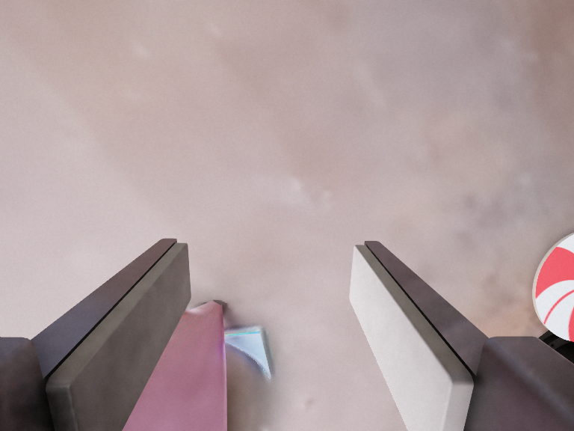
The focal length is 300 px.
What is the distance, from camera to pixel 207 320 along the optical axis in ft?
0.723

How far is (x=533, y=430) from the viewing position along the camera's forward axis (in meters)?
0.029

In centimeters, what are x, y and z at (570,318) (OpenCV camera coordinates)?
(23.9, 8.6, 24.8)

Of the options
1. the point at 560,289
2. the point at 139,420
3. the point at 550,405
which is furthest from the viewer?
the point at 560,289

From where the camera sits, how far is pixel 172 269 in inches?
2.72

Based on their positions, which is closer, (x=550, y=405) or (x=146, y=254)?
(x=550, y=405)

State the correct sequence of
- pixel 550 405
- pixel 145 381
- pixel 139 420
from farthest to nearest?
pixel 139 420 > pixel 145 381 > pixel 550 405

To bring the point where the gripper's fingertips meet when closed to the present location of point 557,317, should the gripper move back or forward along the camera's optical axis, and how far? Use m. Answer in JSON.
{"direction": "forward", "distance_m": 0.163}

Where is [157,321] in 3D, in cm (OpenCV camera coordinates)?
(-2.7, 2.2, 6.1)

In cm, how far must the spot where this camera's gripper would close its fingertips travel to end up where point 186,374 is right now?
17.0

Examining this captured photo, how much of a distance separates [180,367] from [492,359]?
221 mm

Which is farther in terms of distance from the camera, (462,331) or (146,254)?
(146,254)

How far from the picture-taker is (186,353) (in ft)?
0.696

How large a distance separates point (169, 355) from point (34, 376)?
0.666ft

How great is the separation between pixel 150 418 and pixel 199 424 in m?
0.033

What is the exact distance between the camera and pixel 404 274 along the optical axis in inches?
2.52

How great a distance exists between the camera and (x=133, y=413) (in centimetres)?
19.6

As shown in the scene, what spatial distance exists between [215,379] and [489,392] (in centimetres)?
21.6

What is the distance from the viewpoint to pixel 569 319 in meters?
0.248

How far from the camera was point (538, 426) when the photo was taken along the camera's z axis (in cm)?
2.8

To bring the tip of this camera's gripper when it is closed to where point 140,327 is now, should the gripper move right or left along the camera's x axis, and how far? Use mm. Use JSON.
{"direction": "left", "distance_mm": 22}

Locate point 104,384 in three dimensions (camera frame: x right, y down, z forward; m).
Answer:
(-0.026, 0.024, 0.042)

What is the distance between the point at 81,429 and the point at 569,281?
333 millimetres

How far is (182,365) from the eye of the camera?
20.9 centimetres

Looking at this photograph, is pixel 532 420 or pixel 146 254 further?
pixel 146 254

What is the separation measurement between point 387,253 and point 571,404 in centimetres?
5.0

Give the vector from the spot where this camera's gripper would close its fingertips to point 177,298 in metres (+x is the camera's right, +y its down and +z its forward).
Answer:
(-0.023, 0.005, -0.011)
